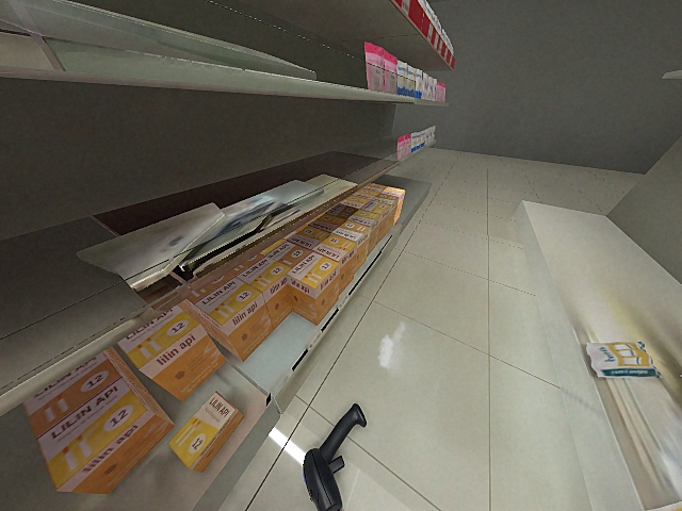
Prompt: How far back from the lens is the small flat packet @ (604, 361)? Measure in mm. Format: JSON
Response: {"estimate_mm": 494}

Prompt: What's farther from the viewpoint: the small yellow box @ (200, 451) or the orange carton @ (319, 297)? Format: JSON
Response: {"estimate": "orange carton"}

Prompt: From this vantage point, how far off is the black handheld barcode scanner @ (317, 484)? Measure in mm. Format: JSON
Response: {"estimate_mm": 355}

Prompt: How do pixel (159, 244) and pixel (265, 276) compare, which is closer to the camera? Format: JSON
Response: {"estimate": "pixel (159, 244)"}

